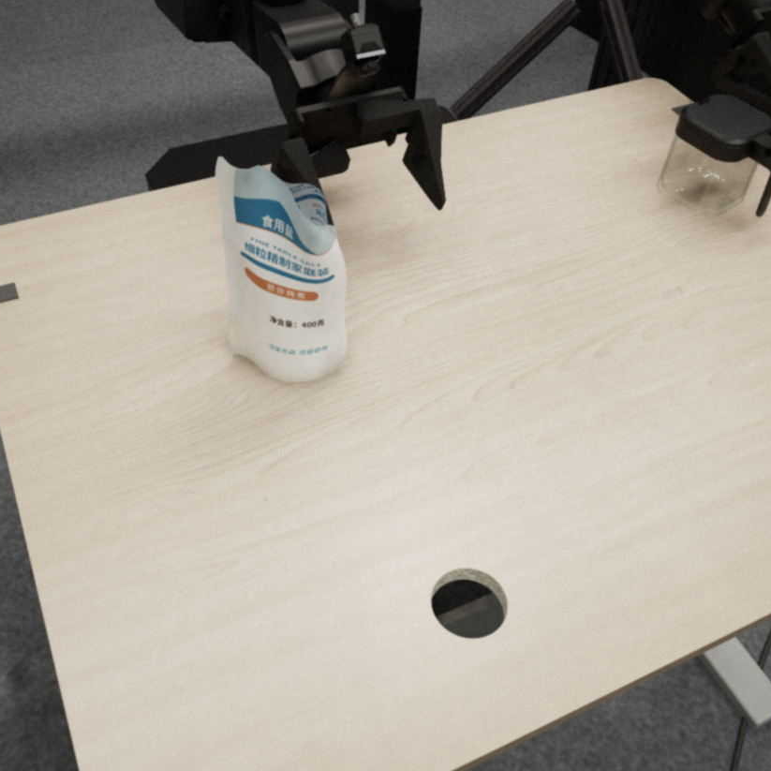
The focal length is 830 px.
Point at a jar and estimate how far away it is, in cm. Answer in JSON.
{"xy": [729, 144], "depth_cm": 75.5}
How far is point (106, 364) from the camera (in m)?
0.668
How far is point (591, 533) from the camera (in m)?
0.582
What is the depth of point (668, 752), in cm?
110.0
